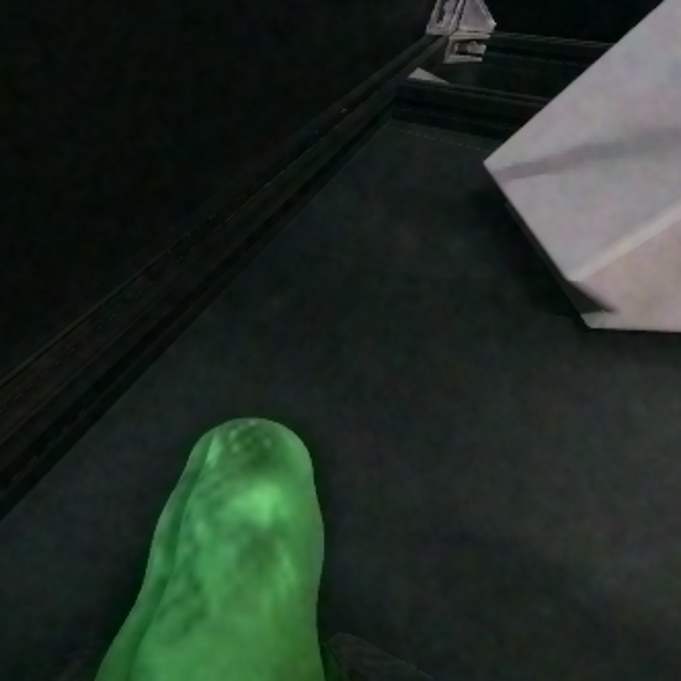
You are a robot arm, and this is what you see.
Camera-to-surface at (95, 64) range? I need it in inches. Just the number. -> 3.2
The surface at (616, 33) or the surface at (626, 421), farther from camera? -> surface at (616, 33)
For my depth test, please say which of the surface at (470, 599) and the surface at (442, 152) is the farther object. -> surface at (442, 152)
